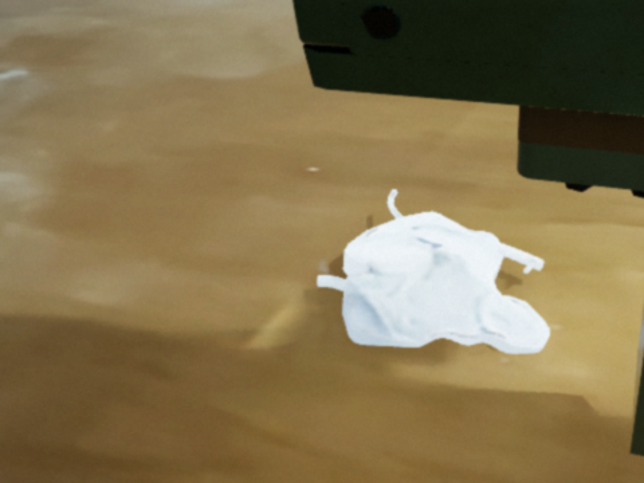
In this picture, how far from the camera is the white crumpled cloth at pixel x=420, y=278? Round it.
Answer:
9 inches
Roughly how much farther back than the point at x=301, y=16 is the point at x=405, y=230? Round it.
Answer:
5 inches
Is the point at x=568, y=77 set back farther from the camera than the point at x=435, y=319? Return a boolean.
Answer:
false
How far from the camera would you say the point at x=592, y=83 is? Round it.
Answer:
4 inches
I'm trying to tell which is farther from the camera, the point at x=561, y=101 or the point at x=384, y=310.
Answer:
the point at x=384, y=310
